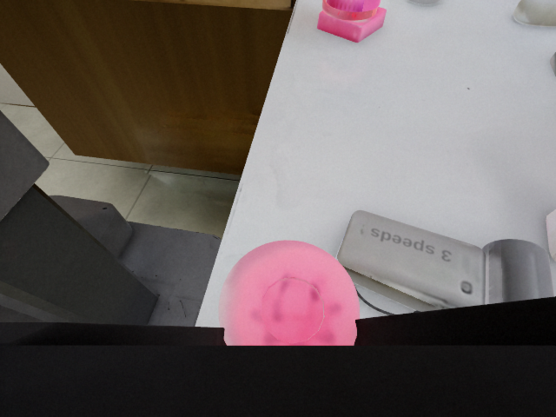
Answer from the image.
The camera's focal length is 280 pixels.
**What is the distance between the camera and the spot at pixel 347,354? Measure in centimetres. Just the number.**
2.1

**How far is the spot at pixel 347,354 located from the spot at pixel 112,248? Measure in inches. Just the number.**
32.7

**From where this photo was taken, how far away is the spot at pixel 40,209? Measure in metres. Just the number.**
0.353

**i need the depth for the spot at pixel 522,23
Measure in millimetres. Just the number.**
423

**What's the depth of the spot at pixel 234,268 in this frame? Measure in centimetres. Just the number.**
10.3

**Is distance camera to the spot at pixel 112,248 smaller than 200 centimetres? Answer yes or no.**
Yes

